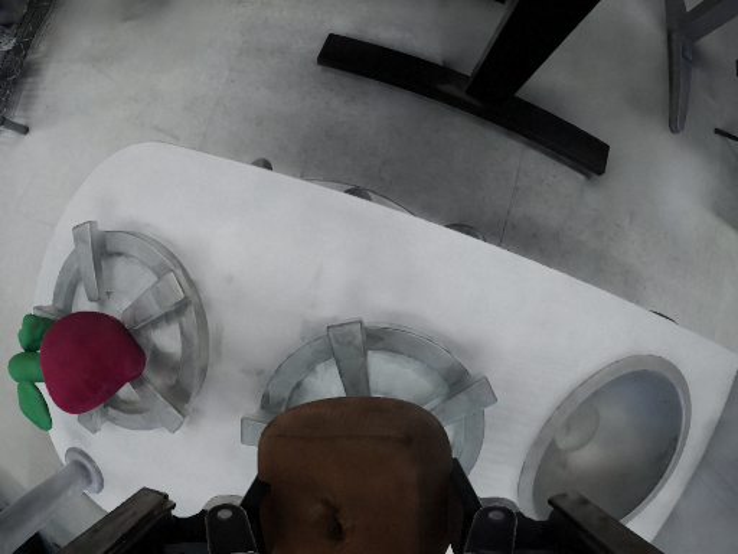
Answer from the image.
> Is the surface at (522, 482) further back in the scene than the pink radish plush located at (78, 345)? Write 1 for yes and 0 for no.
1
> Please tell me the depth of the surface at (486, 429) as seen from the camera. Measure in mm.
Approximately 201 mm.
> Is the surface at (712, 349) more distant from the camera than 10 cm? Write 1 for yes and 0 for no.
1
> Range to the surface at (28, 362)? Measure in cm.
Approximately 14.6 cm.
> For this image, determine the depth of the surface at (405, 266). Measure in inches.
About 7.7 in from the camera.
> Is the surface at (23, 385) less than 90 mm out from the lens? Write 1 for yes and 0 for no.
0
